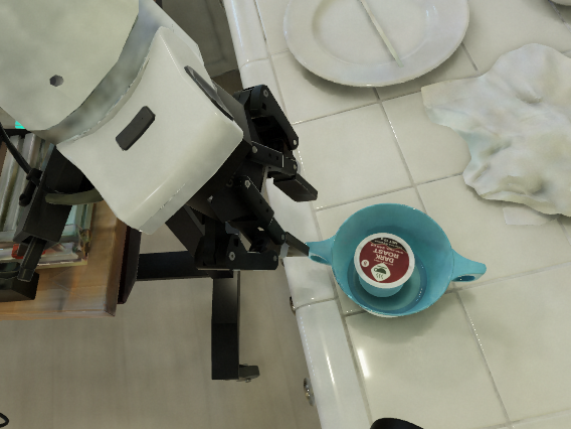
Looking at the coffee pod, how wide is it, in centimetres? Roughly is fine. 5
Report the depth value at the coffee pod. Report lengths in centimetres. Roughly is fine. 40
